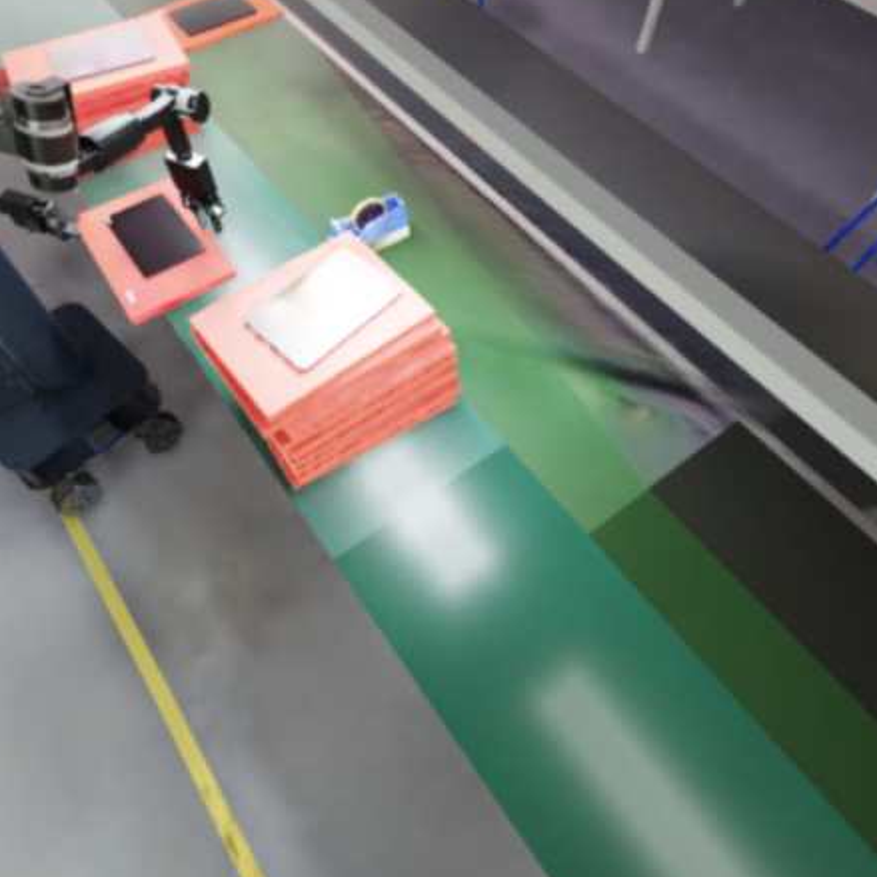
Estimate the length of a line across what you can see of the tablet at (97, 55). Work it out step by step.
Actual span: about 25.0 cm
Opposite edges: (52, 67), (147, 43)
Span in pixels = sqrt((147 - 52)^2 + (67 - 43)^2) = 98 px
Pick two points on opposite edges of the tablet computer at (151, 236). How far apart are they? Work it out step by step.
Actual span: about 16.8 cm
Opposite edges: (127, 253), (181, 216)
Span in pixels = sqrt((181 - 127)^2 + (253 - 216)^2) = 65 px
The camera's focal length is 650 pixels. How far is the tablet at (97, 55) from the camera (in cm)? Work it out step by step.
Distance = focal length * actual span / span in pixels = 650 * 25.0 / 98 = 165.8 cm
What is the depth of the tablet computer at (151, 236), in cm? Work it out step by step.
Distance = focal length * actual span / span in pixels = 650 * 16.8 / 65 = 168.0 cm
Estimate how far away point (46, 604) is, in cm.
195.7
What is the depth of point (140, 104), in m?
1.750
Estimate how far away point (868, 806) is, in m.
1.053
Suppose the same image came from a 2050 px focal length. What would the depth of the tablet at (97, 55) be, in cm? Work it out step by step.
Distance = focal length * actual span / span in pixels = 2050 * 25.0 / 98 = 523.0 cm
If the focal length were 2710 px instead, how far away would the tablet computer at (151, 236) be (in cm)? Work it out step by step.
Distance = focal length * actual span / span in pixels = 2710 * 16.8 / 65 = 700.4 cm
